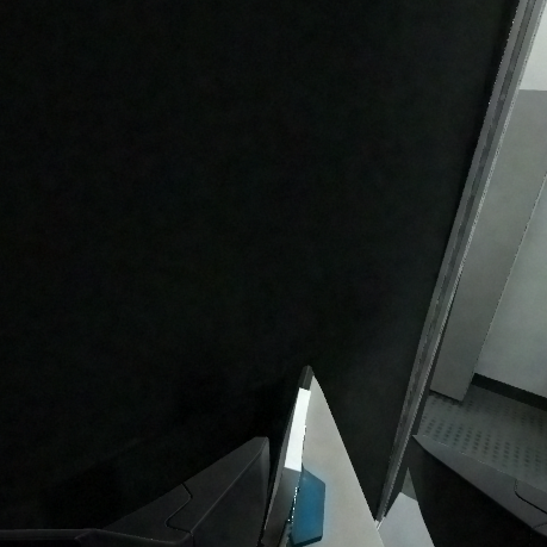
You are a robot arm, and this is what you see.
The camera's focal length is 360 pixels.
**Question:** From the camera, how far is the surface at (375, 361)?
**Answer:** 400 millimeters.

**Question:** From the camera, how far is the surface at (414, 292)?
**Answer:** 445 millimeters.

**Question:** From the camera, how far is the surface at (528, 11)?
**Answer:** 436 millimeters.

**Question:** From the camera, how far is the surface at (518, 497)?
**Answer:** 53 millimeters.

**Question:** From the camera, how far is the surface at (2, 454)?
**Answer:** 134 millimeters.

**Question:** From the camera, how far is the surface at (193, 212)?
**Answer:** 179 millimeters.

